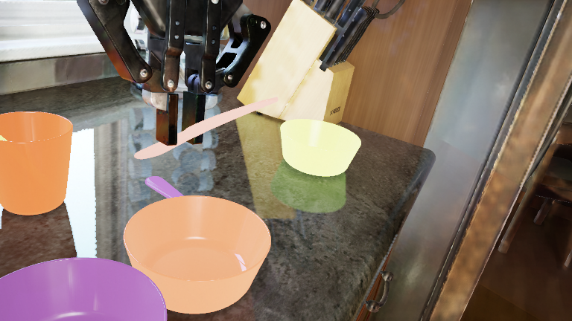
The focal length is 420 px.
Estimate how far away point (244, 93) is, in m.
0.80
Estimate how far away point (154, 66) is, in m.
0.29
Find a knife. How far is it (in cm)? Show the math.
Pixel: (352, 26)
Edge pixels: (322, 70), (364, 8)
Apparent span = √((364 - 322)² + (70 - 8)²) = 75 px
Physical span ≈ 11.8 cm
Distance = focal length · physical span / apparent span = 420 · 11.8 / 75 = 66.1 cm
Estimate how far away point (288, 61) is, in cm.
73.1
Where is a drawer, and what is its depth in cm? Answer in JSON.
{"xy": [371, 305], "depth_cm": 56.2}
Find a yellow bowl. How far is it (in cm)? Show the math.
Pixel: (338, 142)
Edge pixels: (281, 139), (353, 157)
Apparent span = √((353 - 281)² + (157 - 139)²) = 74 px
Physical span ≈ 10.5 cm
Distance = focal length · physical span / apparent span = 420 · 10.5 / 74 = 59.6 cm
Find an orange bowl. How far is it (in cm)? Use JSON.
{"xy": [196, 258], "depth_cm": 38.7}
